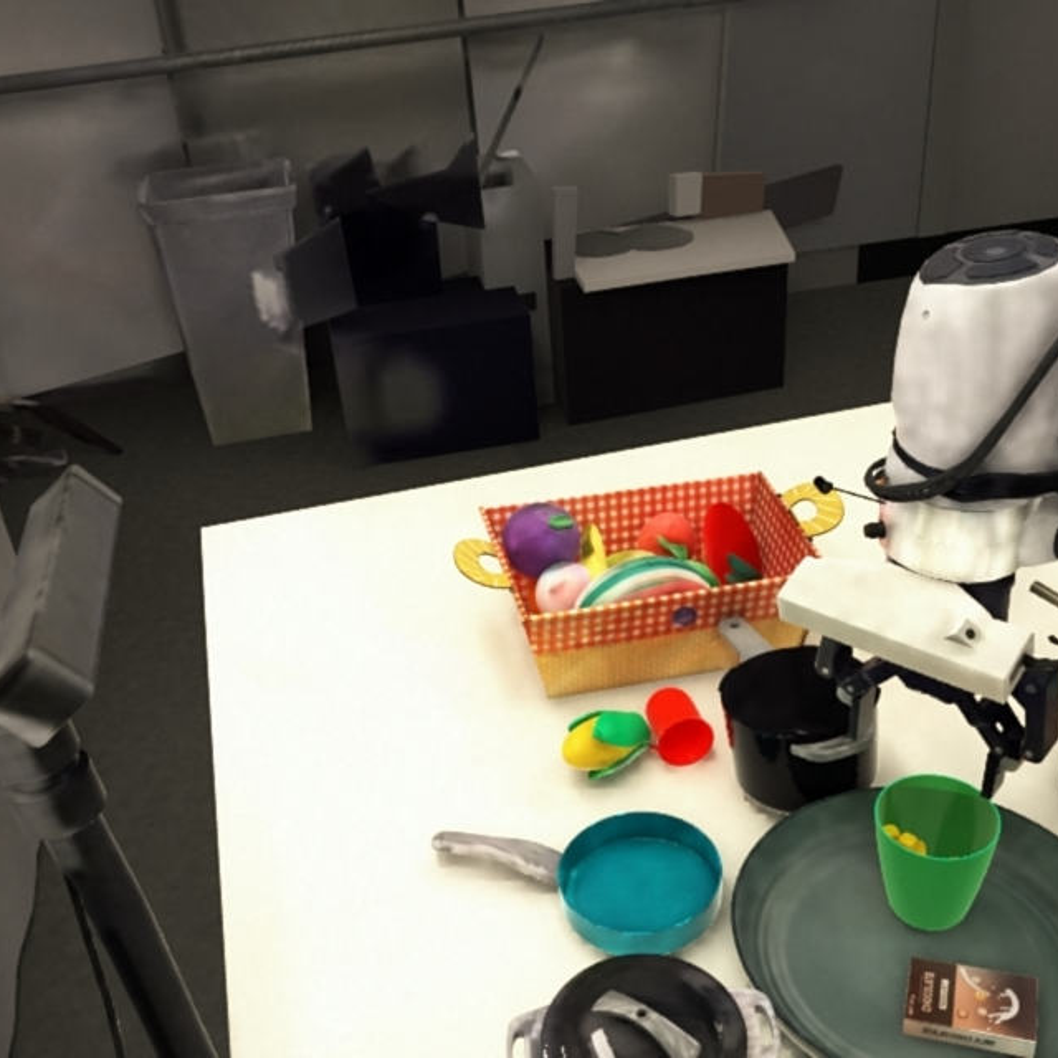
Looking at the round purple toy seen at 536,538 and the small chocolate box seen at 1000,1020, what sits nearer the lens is the small chocolate box.
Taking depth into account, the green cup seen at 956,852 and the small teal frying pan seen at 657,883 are 20.4 cm apart.
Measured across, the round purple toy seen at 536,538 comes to 6.7 cm.
